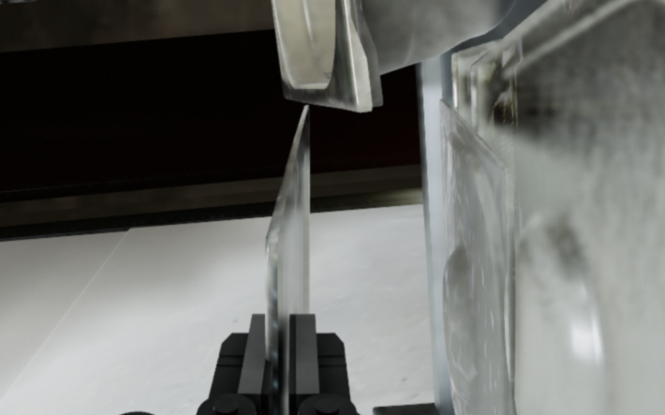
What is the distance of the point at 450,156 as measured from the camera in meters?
0.506

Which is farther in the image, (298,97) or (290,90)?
(290,90)

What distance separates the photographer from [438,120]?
0.607 m

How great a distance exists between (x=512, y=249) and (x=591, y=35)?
0.093 m

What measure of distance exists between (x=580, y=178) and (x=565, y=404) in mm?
75

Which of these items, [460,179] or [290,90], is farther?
[290,90]

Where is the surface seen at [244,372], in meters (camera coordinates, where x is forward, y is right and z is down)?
(0.161, -0.020, 0.037)

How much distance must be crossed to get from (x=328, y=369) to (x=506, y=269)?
161 millimetres

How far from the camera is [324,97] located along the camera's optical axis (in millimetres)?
402

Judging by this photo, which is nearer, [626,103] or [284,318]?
[284,318]

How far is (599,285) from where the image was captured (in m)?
0.230

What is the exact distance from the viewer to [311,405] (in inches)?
5.87

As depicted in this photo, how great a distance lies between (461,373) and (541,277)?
0.187 meters

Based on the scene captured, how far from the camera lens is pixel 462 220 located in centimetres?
45.3

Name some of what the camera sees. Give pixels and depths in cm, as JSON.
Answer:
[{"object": "rectangular lid", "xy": [480, 243], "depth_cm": 36.3}]

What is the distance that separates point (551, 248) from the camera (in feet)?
0.842

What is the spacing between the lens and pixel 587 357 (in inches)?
9.13

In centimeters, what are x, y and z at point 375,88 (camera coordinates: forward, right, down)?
(31.5, 1.9, -5.2)
